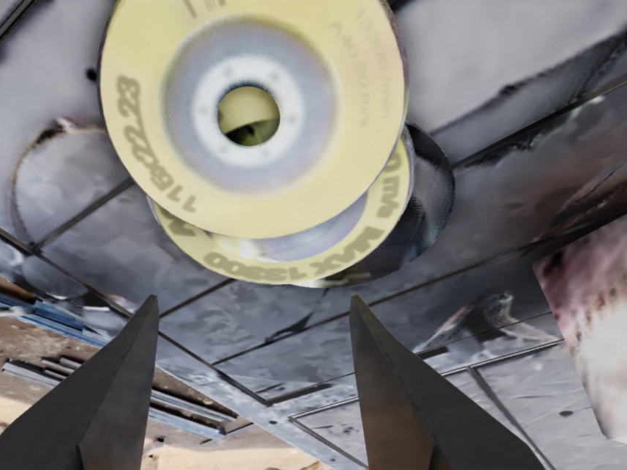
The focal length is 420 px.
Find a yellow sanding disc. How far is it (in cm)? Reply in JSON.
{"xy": [345, 145], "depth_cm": 15.0}
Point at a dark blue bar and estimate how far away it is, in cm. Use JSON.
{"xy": [15, 297], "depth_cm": 133.6}
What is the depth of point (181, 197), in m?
0.166
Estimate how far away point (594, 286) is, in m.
0.178
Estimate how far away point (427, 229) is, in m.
0.197
